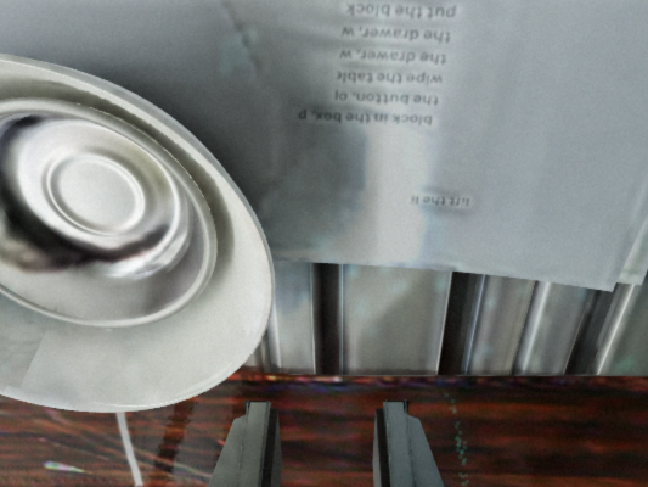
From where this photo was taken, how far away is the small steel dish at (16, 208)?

About 155 mm from the camera.

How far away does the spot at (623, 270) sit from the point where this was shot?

Around 162 mm.

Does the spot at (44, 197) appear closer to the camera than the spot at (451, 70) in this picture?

nope

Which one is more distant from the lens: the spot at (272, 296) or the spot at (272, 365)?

My answer is the spot at (272, 365).

